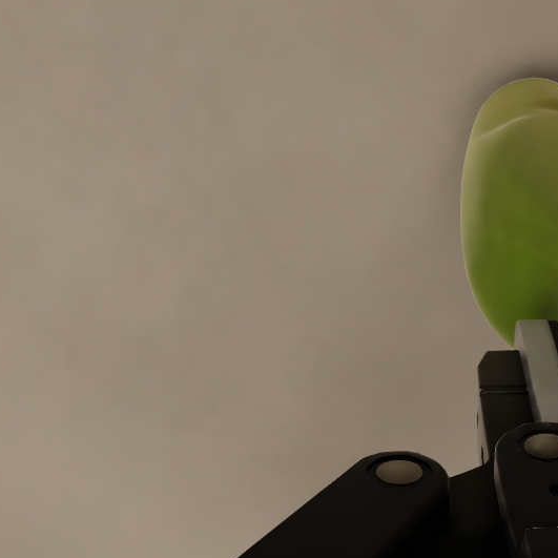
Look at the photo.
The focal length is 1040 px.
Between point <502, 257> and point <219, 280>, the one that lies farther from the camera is point <219, 280>.
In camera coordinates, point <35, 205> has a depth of 28 cm.
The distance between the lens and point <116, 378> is 31 cm.
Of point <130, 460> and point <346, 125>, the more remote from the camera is point <130, 460>.
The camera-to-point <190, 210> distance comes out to 28 cm.
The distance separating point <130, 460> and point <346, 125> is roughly 13 cm.
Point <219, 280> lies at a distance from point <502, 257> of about 13 cm.
